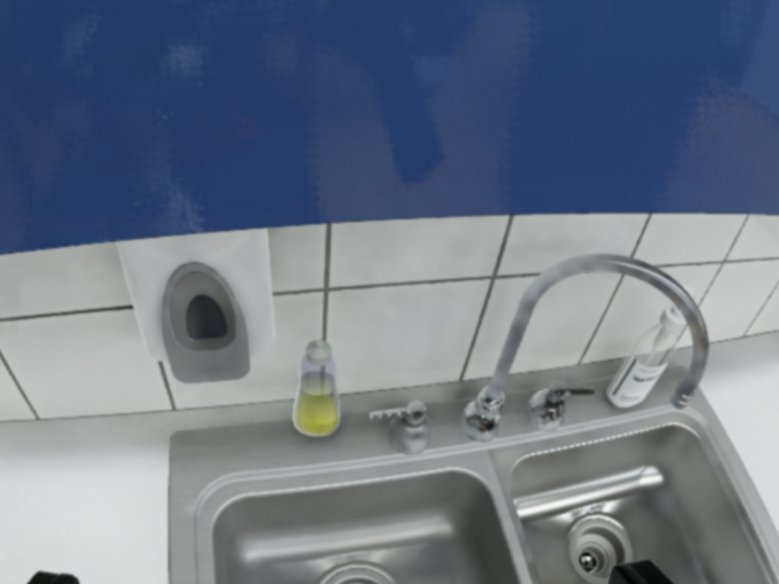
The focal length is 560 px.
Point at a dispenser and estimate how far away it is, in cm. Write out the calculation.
Location: (209, 321)
Endpoints: (161, 325), (244, 318)
Span in the image = sqrt((244 - 161)**2 + (325 - 318)**2) = 83 px
Physical span ~ 7.4 cm
Distance from the camera = focal length * physical span / span in the image = 560 * 7.4 / 83 = 49.9 cm
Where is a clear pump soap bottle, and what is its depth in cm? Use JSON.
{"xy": [628, 381], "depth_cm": 71.1}
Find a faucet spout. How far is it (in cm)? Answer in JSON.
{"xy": [573, 263], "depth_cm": 50.6}
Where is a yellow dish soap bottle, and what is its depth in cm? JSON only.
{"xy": [319, 381], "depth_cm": 64.4}
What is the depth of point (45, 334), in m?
0.61
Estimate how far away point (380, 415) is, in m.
0.67
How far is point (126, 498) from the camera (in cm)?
65.1
